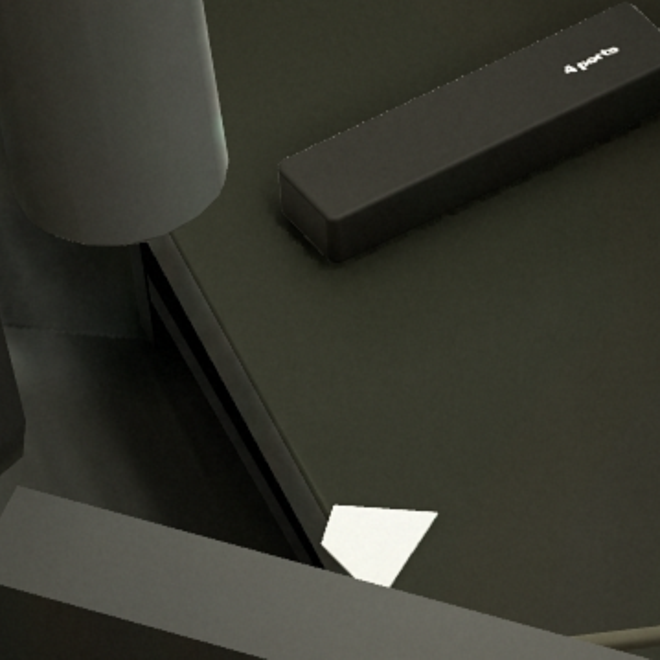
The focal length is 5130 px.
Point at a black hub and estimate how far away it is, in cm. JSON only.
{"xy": [587, 105], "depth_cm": 114.4}
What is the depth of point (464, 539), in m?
1.080
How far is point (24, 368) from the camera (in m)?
2.307
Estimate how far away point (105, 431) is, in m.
2.280
